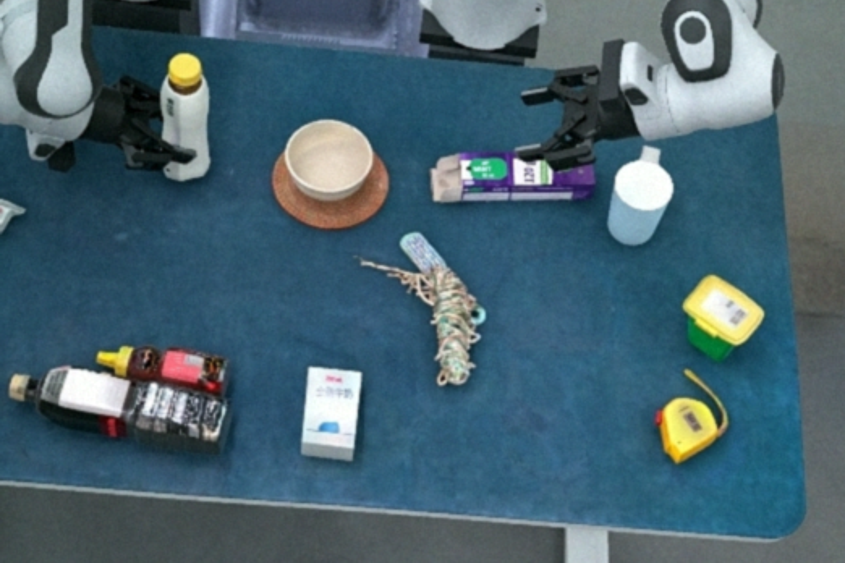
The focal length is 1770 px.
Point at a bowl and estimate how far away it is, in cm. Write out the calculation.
Location: (339, 146)
Opposite edges: (284, 160), (371, 160)
Span in the image = 371 - 284 = 87 px
Real span ≈ 11.6 cm
Depth = focal length * real span / span in the image = 1770 * 11.6 / 87 = 236.0 cm
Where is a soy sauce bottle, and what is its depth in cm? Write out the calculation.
Location: (133, 416)
Opposite edges: (26, 386), (227, 428)
Span in the image = sqrt((227 - 26)^2 + (428 - 386)^2) = 205 px
Real span ≈ 25.2 cm
Depth = focal length * real span / span in the image = 1770 * 25.2 / 205 = 217.6 cm
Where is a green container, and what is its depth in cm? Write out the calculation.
Location: (709, 322)
Opposite edges: (689, 295), (745, 341)
Span in the image = sqrt((745 - 689)^2 + (341 - 295)^2) = 72 px
Real span ≈ 9.4 cm
Depth = focal length * real span / span in the image = 1770 * 9.4 / 72 = 231.1 cm
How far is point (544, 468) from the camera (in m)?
2.24
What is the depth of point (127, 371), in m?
2.21
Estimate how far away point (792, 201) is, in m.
3.38
